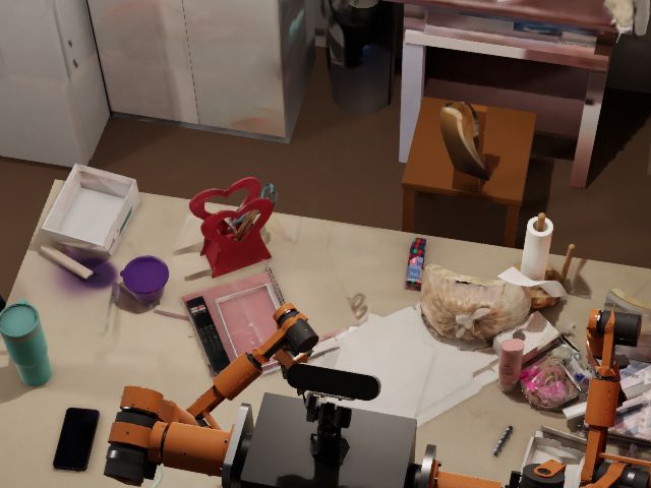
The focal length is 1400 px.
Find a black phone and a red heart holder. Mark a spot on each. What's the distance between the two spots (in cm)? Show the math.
Black phone: at (73, 430), depth: about 322.0 cm
Red heart holder: at (217, 228), depth: about 346.7 cm
Gap across the image: about 56.1 cm
Depth gap = 346.7 - 322.0 = 24.7 cm
Total distance = sqrt(gap across the image^2 + depth gap^2) = sqrt(56.1^2 + 24.7^2) = 61.3 cm
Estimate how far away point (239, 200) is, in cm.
462.7
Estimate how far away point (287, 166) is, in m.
4.71
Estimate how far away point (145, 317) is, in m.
3.42
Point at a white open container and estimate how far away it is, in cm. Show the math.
Position in the image: (86, 192)
Edge pixels: (74, 246), (113, 172)
Span in pixels = sqrt((113 - 74)^2 + (246 - 172)^2) = 84 px
Actual span: about 21.5 cm
Distance from the camera = focal length * actual span / span in pixels = 1400 * 21.5 / 84 = 358.3 cm
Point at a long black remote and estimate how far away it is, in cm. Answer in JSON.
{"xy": [196, 305], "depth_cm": 341.0}
